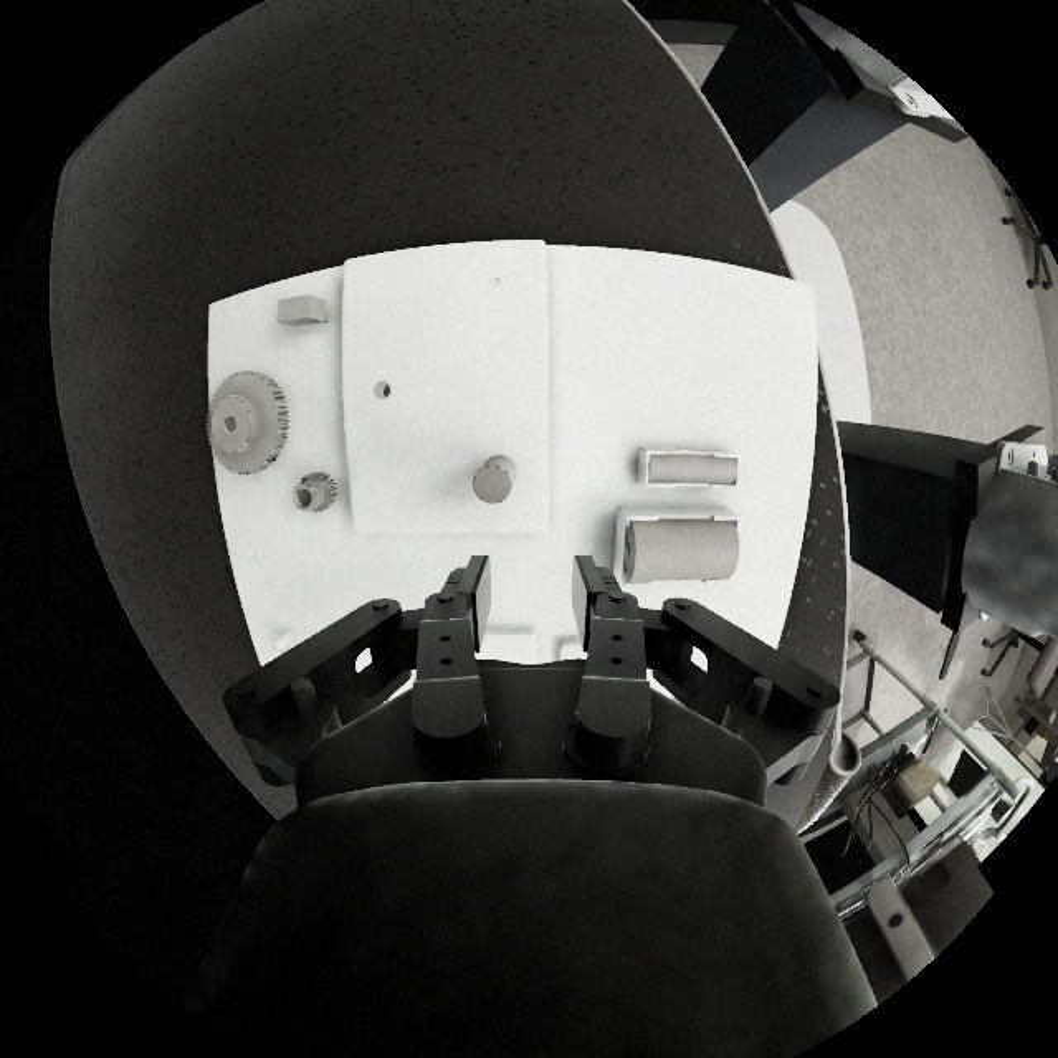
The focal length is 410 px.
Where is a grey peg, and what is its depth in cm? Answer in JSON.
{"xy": [491, 483], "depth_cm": 16.4}
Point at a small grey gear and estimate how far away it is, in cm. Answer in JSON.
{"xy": [314, 491], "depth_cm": 19.5}
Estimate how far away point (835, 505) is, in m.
0.22
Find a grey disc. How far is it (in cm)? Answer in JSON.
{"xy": [253, 409], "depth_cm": 18.7}
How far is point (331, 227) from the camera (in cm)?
17.6
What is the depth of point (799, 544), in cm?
22.3
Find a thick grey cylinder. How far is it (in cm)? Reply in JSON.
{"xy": [681, 541], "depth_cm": 19.1}
